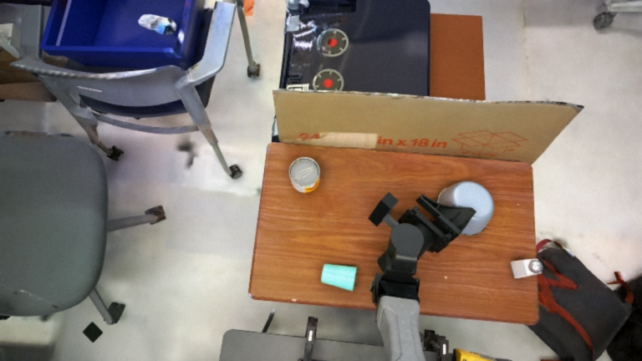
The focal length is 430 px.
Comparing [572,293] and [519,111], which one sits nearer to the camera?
[519,111]

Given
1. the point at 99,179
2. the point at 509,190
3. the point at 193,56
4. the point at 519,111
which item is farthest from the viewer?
the point at 193,56

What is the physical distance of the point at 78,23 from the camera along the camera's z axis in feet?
4.15

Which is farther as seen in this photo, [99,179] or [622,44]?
[622,44]

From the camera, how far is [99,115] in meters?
1.36

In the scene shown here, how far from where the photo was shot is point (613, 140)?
5.844 ft

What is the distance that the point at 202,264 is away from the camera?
1.66 meters

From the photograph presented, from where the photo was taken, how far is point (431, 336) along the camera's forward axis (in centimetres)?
91.5

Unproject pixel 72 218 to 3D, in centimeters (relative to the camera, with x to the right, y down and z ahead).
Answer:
(-69.3, 10.6, 119.1)

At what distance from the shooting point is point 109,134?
5.917 feet

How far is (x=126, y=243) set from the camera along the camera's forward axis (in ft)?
5.52

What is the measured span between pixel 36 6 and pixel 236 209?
918 mm

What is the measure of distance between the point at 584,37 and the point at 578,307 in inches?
46.81

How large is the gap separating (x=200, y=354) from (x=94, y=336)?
40.2 centimetres

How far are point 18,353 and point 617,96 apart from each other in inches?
102.31

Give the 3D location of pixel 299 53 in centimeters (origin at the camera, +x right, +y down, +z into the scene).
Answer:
(-5.8, -34.2, 115.4)

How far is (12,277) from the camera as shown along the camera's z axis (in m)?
1.15
